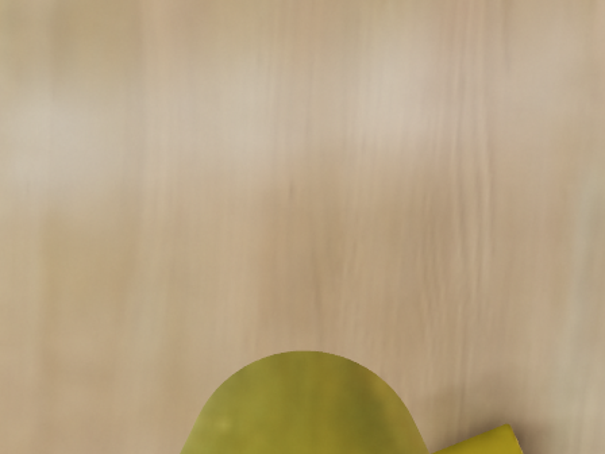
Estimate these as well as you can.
How far does the spot at 56,276 lie from the point of view of this shot? about 13.8 inches
I'd like to know the distance between the spot at 234,350 and the spot at 209,29. about 4.5 inches
What depth would a depth sensor at the camera report for the spot at 108,204? about 13.5 inches
Along the viewing direction, how far away is the spot at 234,350? about 13.8 inches
distance from camera to the spot at 380,366? about 13.7 inches
